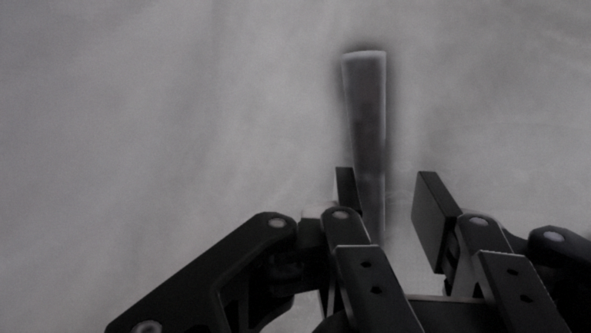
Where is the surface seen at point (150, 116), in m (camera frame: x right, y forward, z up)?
(-0.048, 0.146, 0.017)

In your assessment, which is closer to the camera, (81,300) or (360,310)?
(360,310)

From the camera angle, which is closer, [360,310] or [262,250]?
[360,310]

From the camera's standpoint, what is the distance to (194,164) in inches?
7.14

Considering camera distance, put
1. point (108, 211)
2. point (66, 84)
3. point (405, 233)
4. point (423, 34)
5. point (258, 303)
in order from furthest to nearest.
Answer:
point (405, 233) → point (423, 34) → point (108, 211) → point (258, 303) → point (66, 84)

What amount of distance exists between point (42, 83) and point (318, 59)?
111 millimetres

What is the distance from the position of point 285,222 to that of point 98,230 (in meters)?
0.074

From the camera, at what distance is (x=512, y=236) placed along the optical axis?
130mm

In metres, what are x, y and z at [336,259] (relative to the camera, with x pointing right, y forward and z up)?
(0.009, 0.100, -0.021)

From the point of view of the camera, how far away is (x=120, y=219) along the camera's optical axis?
16.4 centimetres

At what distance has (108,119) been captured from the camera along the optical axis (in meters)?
0.125

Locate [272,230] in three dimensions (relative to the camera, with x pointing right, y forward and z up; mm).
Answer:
(-6, 117, -17)

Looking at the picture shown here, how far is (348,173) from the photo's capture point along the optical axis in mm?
160

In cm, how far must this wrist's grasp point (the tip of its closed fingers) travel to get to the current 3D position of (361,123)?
3.1

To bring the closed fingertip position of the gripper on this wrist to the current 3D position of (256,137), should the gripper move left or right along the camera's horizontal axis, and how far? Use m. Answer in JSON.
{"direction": "left", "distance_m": 0.051}

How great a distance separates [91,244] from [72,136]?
54 millimetres

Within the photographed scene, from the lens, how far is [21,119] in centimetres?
9.7

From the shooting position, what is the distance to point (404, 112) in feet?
0.614

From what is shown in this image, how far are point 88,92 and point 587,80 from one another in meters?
0.177

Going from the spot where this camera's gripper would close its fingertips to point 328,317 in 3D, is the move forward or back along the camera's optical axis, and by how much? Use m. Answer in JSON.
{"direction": "back", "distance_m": 0.074}

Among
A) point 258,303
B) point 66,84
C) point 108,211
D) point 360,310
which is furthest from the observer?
point 108,211

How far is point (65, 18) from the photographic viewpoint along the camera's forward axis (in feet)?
0.306

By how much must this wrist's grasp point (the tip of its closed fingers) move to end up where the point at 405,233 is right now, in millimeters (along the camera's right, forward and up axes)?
(17, 28, -20)

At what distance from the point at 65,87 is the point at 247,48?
3.07 inches

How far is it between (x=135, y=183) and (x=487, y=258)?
0.119 meters

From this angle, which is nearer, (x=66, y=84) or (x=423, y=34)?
(x=66, y=84)

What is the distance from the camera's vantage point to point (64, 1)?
0.091 m
